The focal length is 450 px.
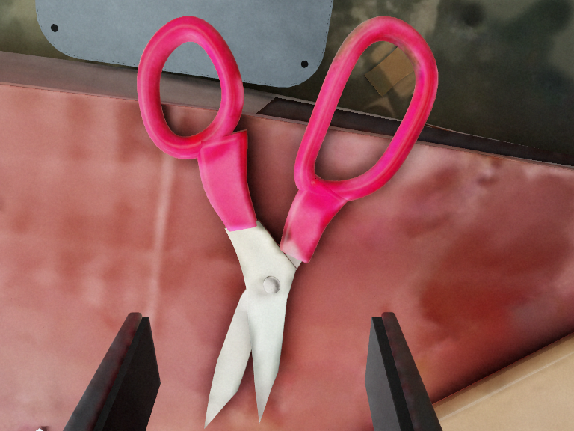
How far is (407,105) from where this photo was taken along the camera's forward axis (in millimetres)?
1155

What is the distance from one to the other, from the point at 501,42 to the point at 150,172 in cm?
116.5

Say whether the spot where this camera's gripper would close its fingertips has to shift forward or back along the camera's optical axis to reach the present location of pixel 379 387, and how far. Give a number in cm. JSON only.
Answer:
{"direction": "back", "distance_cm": 1.8}

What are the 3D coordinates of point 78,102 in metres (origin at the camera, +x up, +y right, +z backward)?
(0.047, -0.086, -0.186)

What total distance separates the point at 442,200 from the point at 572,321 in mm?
89

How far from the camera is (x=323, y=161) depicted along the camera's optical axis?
0.631 ft

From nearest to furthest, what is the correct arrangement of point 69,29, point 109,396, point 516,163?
1. point 109,396
2. point 516,163
3. point 69,29

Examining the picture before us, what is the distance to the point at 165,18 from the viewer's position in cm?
76.6

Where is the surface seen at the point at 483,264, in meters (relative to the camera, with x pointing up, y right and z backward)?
(-0.022, 0.089, -0.205)

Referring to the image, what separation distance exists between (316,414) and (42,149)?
17.9cm

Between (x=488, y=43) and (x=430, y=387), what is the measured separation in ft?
3.644

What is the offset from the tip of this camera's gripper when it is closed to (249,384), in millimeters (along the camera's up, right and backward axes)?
(-41, -11, -78)

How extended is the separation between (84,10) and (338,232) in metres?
0.759

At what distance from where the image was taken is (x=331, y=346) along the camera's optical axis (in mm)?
217

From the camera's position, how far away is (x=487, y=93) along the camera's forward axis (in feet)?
3.760

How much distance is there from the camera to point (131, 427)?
12.2cm

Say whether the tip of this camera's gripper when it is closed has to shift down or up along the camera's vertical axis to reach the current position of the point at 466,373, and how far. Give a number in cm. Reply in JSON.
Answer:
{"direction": "down", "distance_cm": 3.4}

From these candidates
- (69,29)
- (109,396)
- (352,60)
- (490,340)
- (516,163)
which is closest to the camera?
(109,396)

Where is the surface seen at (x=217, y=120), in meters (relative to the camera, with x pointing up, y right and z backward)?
(0.037, -0.027, -0.177)

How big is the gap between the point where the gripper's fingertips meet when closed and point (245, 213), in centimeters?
6.2

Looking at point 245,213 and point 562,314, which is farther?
point 562,314

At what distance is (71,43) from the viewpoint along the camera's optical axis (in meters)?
0.778

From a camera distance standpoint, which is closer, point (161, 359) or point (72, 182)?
point (72, 182)

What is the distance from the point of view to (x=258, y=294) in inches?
7.90

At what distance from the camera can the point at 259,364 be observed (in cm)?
21.1

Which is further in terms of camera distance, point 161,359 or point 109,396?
point 161,359

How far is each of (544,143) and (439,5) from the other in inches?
17.75
